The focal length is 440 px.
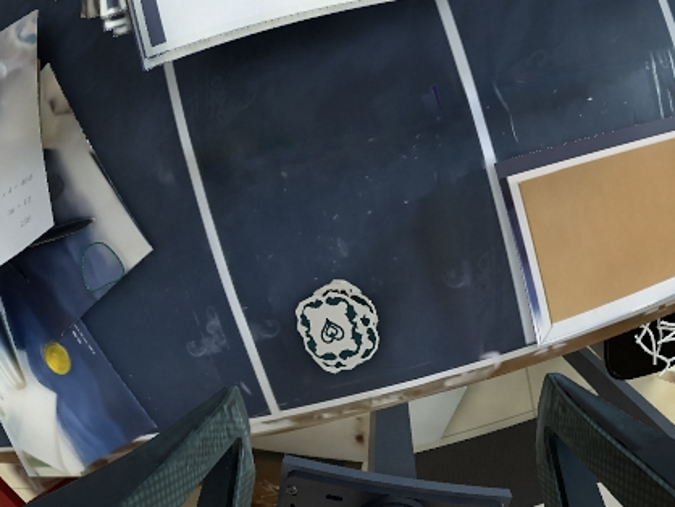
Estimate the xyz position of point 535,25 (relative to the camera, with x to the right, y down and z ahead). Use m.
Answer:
(0.150, -0.180, 0.290)

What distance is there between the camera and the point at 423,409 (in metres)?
1.017

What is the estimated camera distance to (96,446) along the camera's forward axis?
1.288ft

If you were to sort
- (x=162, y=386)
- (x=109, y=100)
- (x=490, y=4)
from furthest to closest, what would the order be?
(x=162, y=386) → (x=109, y=100) → (x=490, y=4)

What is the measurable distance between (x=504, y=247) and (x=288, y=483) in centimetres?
26.7

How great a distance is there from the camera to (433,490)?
34.5 centimetres

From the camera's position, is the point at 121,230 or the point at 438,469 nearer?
the point at 121,230

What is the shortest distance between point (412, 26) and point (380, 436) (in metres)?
0.401

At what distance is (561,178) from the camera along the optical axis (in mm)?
305

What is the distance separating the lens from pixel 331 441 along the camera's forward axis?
1030 millimetres

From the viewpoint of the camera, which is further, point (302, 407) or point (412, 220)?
point (302, 407)

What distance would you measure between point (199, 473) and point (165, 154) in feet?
1.023

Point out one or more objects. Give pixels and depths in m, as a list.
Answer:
- blue cream leaflet [76, 173]: 0.342 m
- white flat panel [254, 29]: 0.245 m
- tan board [622, 207]: 0.303 m

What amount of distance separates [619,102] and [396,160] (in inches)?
7.54

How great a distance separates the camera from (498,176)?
31.1cm

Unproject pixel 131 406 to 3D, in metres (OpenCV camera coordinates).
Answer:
(-0.199, 0.144, 0.377)

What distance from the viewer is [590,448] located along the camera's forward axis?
6.2 centimetres

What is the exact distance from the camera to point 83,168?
1.117 ft
